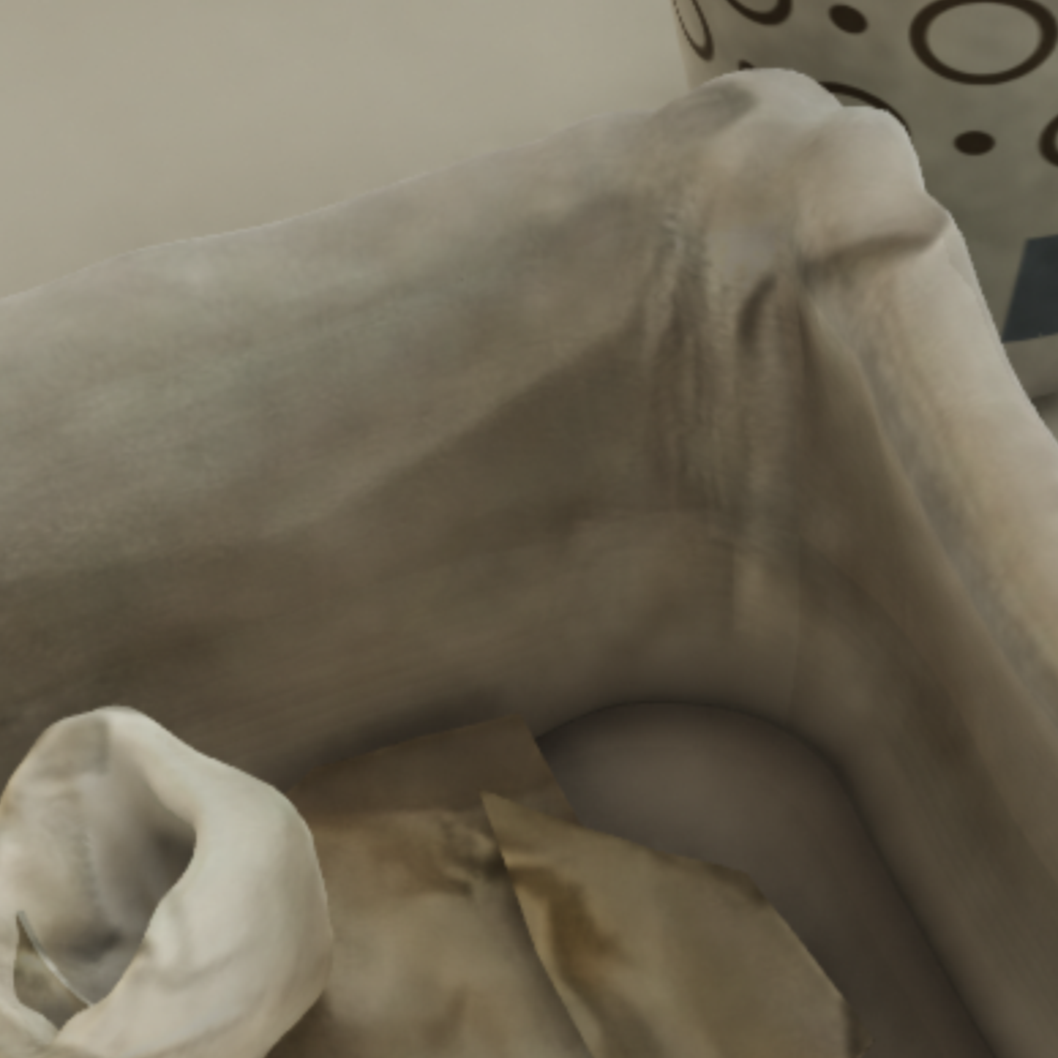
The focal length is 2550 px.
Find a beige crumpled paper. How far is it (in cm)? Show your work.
Position in the image: (756, 1051)
Edges: (586, 1044), (785, 923)
Span in the image = √((785 - 586)² + (1044 - 923)²) = 233 px
Physical span ≈ 2.1 cm
Depth = focal length · physical span / span in the image = 2550 · 2.1 / 233 = 23.0 cm
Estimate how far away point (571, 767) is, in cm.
26.2
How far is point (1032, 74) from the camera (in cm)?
24.2
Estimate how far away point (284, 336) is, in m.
0.213
